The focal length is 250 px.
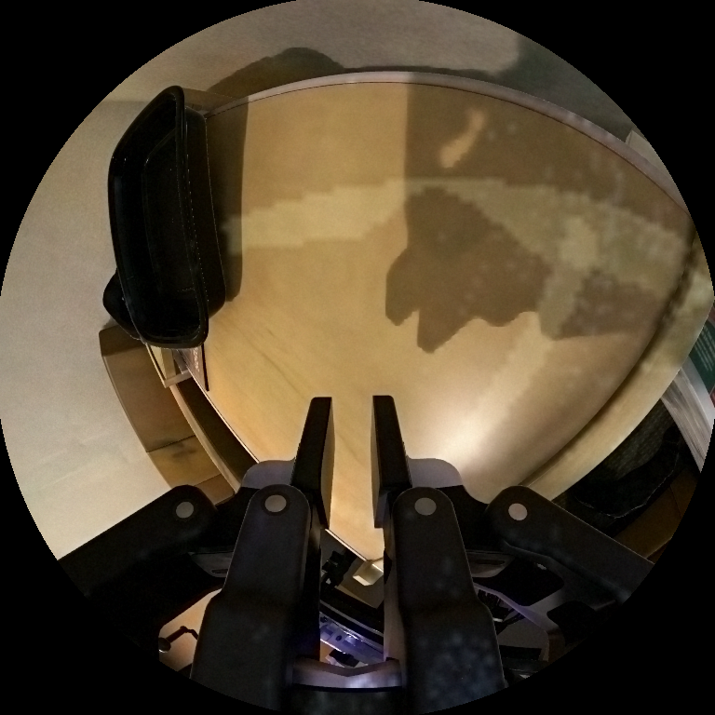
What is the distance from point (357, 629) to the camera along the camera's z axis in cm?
21.1

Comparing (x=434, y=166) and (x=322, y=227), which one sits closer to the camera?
(x=434, y=166)

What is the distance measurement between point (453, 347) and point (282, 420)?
0.14m

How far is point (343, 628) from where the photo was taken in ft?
0.78

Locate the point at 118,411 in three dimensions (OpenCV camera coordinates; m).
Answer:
(-1.019, 0.232, 0.701)

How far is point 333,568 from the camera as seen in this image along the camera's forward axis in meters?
0.28

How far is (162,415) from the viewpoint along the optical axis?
0.74 m

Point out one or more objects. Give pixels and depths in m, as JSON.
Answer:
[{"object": "black container", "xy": [154, 201], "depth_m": 0.158}, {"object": "dark crumpled clothing", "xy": [598, 495], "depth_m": 0.507}]

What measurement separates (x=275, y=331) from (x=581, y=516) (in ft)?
4.29

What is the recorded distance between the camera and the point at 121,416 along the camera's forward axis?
722 mm

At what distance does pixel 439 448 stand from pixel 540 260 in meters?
0.09

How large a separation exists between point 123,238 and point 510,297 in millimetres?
319

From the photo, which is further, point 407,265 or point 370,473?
point 370,473

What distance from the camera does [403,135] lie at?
0.07 meters

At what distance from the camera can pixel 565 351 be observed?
6.7 centimetres

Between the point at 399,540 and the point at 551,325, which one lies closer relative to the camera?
the point at 399,540

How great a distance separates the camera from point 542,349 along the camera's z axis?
7.3 cm

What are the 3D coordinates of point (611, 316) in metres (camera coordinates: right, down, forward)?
(0.087, -0.014, 0.053)
